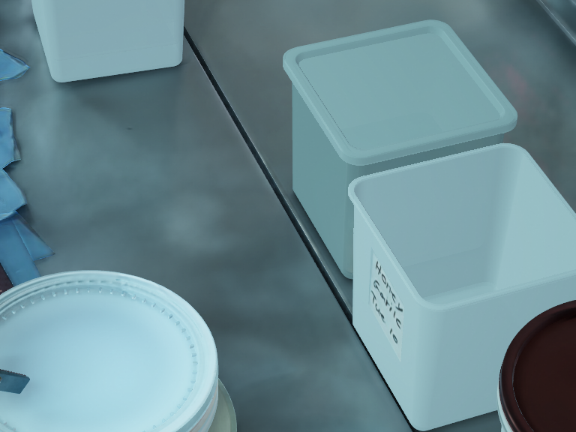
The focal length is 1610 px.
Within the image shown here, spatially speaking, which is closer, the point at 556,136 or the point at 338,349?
the point at 338,349

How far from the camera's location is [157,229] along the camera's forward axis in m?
2.235

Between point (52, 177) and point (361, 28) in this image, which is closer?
point (52, 177)

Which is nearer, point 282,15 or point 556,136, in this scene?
point 556,136

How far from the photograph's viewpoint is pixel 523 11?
2652 mm

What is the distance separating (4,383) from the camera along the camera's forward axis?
5.428ft

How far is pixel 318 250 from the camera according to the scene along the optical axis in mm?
2211

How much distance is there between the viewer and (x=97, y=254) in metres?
2.194

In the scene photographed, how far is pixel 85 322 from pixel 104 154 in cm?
59.3

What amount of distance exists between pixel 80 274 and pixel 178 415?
24.0 cm

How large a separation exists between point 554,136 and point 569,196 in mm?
136

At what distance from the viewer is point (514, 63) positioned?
8.347 ft

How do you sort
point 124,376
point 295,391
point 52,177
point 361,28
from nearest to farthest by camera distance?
1. point 124,376
2. point 295,391
3. point 52,177
4. point 361,28

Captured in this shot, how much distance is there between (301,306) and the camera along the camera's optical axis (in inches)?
83.87

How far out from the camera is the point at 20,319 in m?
1.797

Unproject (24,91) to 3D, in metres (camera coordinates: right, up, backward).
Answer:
(-0.402, 0.189, -2.458)

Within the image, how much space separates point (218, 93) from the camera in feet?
8.172

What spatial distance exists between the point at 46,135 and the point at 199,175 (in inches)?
9.60

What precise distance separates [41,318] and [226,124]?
2.254ft

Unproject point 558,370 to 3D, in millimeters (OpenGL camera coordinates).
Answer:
(296, -170, -1766)

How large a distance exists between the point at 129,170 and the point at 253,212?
0.200m

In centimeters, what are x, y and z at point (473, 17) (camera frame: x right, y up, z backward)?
(30.3, 32.4, -263.5)

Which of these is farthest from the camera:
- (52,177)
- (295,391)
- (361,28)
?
(361,28)
